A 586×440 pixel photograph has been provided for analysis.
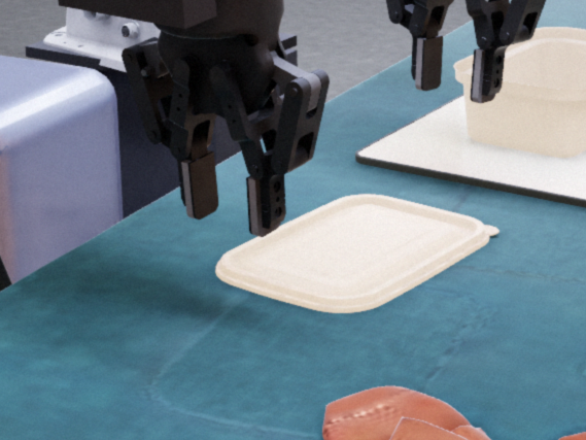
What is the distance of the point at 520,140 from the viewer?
1.226 metres

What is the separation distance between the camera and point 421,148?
124.0 cm

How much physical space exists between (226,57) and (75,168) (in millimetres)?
485

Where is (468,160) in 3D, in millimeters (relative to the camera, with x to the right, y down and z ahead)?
(134, -46, 1213)

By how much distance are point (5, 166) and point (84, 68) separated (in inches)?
6.32

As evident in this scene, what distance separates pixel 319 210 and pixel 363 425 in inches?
12.36

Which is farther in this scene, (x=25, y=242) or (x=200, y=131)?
(x=25, y=242)

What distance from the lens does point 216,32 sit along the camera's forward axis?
0.857m

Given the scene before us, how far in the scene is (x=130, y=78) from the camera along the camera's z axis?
0.937m

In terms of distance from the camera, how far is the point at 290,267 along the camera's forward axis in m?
1.017

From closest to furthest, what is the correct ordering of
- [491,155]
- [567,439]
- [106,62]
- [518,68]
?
[567,439] → [491,155] → [518,68] → [106,62]

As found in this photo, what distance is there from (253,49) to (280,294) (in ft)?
0.595

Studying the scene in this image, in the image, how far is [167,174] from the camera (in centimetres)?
150.9

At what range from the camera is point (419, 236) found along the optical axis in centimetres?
106.4

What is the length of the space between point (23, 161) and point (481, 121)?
36.7cm

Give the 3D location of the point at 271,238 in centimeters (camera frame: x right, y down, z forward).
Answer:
(-1.5, 1.2, 106.8)

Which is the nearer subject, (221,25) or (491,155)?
(221,25)

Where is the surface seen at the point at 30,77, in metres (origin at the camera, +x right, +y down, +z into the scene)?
(-0.223, -0.121, 1.353)

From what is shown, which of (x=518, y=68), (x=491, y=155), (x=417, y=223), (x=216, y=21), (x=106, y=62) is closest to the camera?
(x=216, y=21)

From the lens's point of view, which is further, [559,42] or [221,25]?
[559,42]

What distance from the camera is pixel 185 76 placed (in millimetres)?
897

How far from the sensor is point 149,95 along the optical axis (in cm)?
93.4

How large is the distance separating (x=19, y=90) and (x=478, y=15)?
430mm
